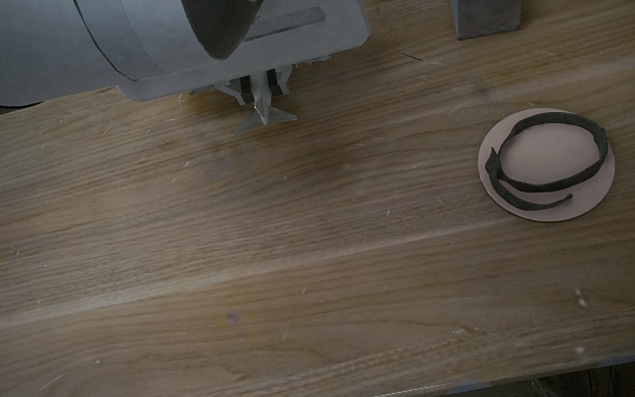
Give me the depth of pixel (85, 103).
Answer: 58.8 cm
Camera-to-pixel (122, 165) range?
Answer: 54.4 cm
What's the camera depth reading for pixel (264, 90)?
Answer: 50.6 cm
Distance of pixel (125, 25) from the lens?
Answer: 25.9 cm
